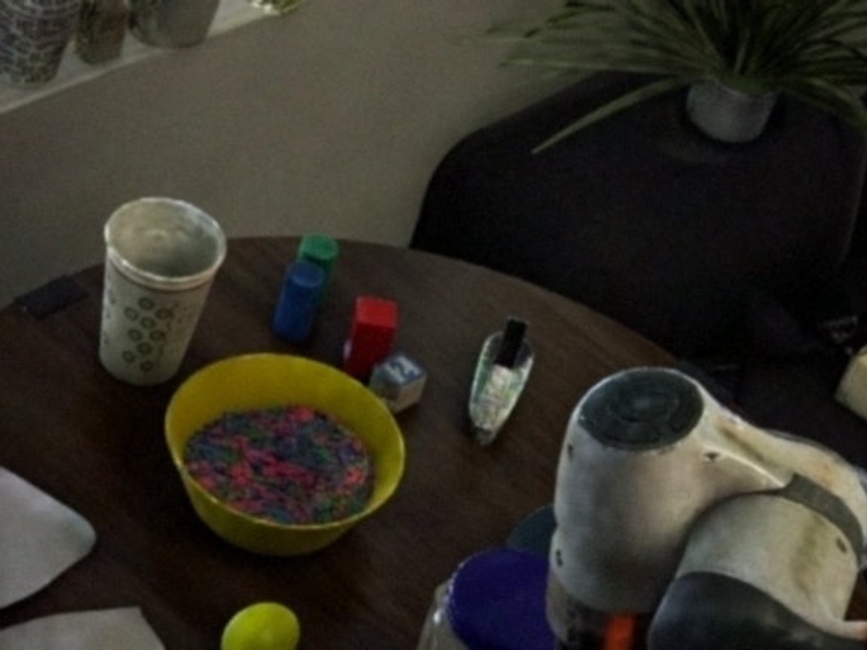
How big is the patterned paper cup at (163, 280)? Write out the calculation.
Physical size ≈ 14.2 cm
Endpoints: (159, 383), (167, 198)
Size in the image = √((167 - 159)² + (383 - 198)²) = 185 px
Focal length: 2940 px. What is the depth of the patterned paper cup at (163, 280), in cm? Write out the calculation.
Distance = focal length × physical size / size in the image = 2940 × 14.2 / 185 = 225.7 cm
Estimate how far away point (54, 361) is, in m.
2.227
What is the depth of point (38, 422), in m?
2.177
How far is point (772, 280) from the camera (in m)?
3.480
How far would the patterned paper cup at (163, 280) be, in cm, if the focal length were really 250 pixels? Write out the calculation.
Distance = focal length × physical size / size in the image = 250 × 14.2 / 185 = 19.2 cm
